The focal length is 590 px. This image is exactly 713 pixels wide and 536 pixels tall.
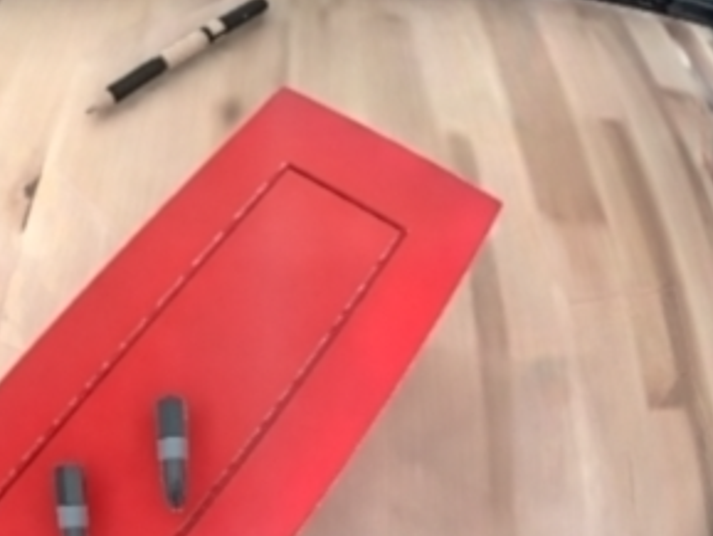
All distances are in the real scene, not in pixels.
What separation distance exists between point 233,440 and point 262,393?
1.3cm

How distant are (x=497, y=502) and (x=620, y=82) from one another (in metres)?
0.290

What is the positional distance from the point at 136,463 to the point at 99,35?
0.309 m

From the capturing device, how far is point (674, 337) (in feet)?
0.910

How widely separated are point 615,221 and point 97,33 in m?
0.335

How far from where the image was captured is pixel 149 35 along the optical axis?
0.335m

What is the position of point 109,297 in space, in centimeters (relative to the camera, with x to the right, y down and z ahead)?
(-6.2, 0.8, 13.9)

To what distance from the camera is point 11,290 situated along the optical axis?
0.242 meters

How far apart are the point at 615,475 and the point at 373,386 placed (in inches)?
6.49

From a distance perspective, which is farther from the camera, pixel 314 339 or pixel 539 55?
pixel 539 55

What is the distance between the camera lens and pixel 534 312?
0.273 m

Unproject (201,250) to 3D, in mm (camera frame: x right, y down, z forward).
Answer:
(-40, -5, 150)

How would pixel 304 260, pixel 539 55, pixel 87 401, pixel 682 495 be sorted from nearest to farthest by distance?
pixel 87 401
pixel 304 260
pixel 682 495
pixel 539 55

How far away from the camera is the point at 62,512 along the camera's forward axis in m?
0.108

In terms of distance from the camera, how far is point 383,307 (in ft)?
0.492

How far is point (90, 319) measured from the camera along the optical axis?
136 millimetres

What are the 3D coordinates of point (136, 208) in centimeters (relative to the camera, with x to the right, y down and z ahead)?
(-10.7, -2.9, 27.2)

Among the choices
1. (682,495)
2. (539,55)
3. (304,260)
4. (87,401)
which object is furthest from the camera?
(539,55)

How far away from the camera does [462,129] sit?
0.324 meters

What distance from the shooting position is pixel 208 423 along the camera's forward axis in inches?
5.07

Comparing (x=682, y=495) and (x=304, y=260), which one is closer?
(x=304, y=260)

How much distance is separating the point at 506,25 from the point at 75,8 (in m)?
0.300

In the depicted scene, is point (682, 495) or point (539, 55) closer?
point (682, 495)
